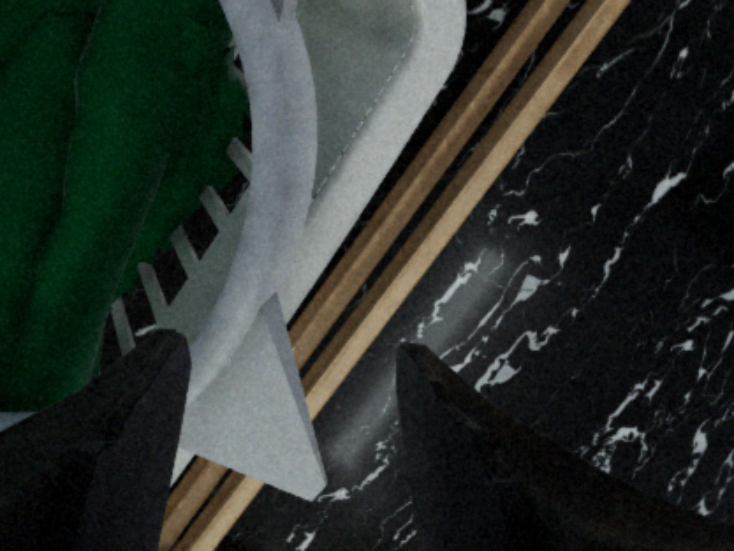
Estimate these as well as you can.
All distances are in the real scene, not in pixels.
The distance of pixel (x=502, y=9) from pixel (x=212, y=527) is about 307 millimetres.
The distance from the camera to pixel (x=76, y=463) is 84 millimetres.
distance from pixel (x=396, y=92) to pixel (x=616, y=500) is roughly 140 millimetres
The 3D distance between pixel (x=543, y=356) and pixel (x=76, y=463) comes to 436 millimetres.
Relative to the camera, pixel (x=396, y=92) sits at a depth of 197 millimetres.
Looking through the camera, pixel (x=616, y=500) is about 81 millimetres away.
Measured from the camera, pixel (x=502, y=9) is 362 millimetres away.
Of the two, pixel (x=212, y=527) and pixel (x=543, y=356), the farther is pixel (x=543, y=356).
